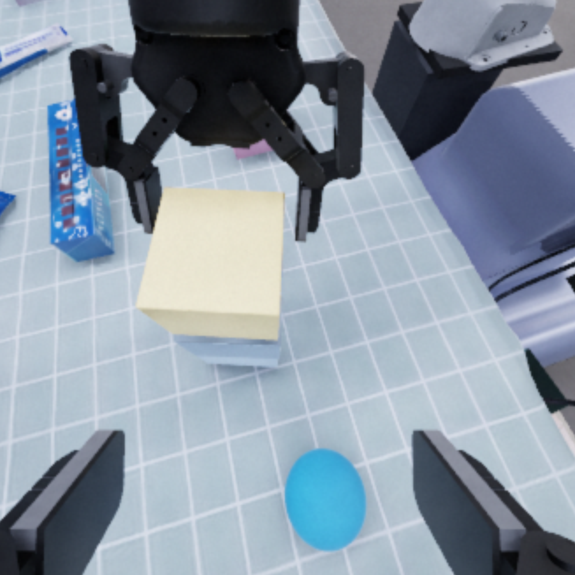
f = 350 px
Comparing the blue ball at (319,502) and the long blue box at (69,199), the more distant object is the long blue box.
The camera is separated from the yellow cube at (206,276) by 17.6 cm.
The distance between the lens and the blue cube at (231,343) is 23.9 cm.
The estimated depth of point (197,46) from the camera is 13.3 cm.
